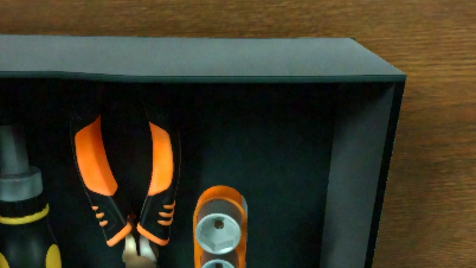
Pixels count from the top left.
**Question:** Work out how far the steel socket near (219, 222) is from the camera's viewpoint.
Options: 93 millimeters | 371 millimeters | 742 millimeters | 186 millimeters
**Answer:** 186 millimeters

